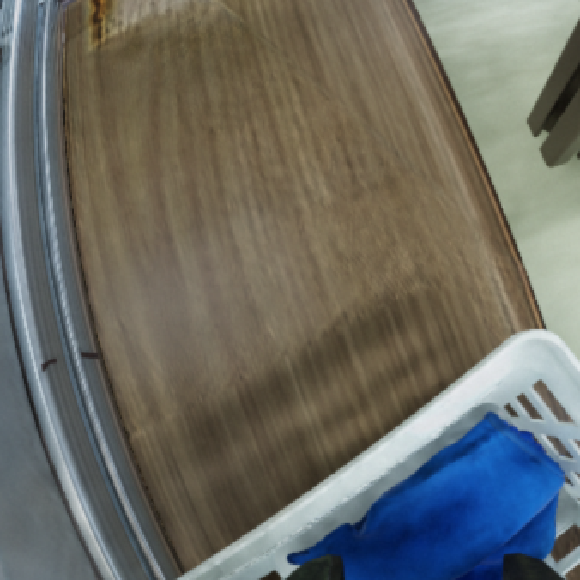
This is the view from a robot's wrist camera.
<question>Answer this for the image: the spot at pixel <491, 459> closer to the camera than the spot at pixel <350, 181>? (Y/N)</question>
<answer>Y</answer>
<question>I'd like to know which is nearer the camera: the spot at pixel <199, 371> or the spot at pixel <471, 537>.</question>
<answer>the spot at pixel <471, 537></answer>
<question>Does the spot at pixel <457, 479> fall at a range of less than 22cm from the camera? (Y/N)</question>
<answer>Y</answer>
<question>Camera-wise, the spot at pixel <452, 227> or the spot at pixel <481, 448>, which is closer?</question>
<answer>the spot at pixel <481, 448></answer>
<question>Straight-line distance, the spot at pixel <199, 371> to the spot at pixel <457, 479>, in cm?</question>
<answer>about 10.2cm</answer>
